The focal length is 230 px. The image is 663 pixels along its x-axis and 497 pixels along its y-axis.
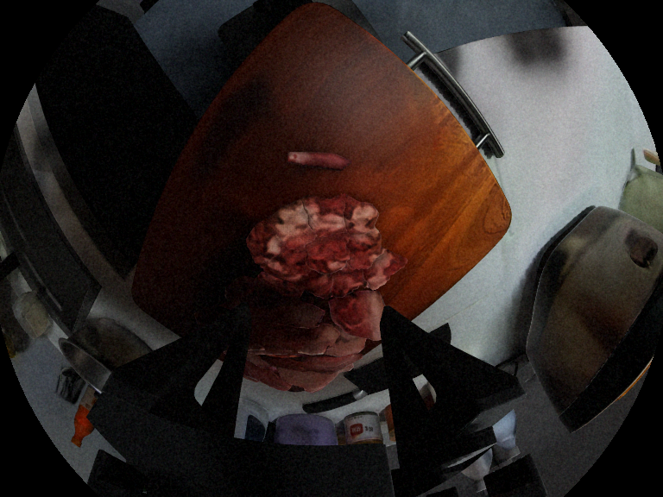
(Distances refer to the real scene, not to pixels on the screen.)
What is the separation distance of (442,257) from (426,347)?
173 mm

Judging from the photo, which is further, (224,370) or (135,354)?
(135,354)

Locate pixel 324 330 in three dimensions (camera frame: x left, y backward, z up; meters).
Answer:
(0.007, -0.228, -0.084)

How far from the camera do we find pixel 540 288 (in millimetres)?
248

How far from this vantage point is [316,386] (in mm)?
248

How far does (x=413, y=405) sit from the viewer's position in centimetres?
8.2

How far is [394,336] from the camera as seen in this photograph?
9.4cm

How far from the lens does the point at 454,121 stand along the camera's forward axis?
0.521ft

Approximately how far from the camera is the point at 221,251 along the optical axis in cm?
20.5

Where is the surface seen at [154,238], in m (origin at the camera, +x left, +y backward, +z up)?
(0.184, -0.194, 0.010)

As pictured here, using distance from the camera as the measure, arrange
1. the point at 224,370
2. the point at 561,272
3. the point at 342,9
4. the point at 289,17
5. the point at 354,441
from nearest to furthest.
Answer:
the point at 224,370
the point at 289,17
the point at 561,272
the point at 354,441
the point at 342,9

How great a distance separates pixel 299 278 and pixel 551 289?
337 mm

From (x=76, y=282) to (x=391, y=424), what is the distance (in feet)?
3.020

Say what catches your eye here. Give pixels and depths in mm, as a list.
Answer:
- brown wooden cutting board (365, 121): 160 mm
- grey sink (67, 269): 374 mm
- raw meat slice (256, 372): 245 mm
- round can (365, 430): 376 mm

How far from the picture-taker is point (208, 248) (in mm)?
203

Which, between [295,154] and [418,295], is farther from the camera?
[418,295]

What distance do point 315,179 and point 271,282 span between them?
3.72 inches

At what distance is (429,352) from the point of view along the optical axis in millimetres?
65
